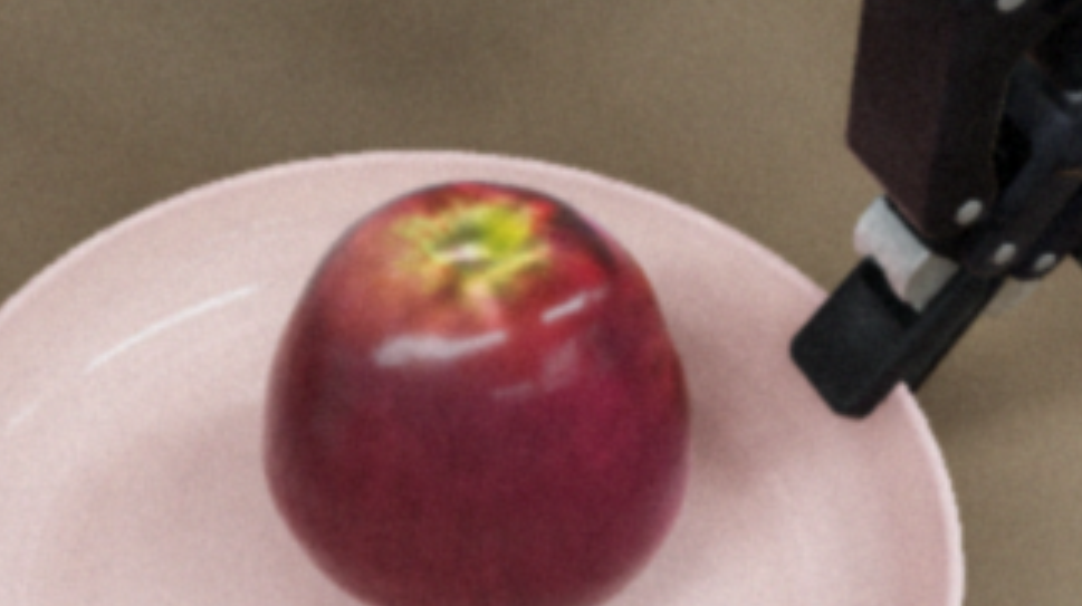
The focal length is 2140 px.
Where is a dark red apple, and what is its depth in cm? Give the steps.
Location: (453, 390)
Opposite edges: (261, 408), (693, 408)
Span in pixels = 693 - 261 = 432 px
Physical span ≈ 7.5 cm
Depth = focal length · physical span / span in pixels = 2140 · 7.5 / 432 = 37.2 cm
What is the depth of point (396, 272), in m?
0.358
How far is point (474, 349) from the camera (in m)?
0.350
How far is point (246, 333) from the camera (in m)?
0.458
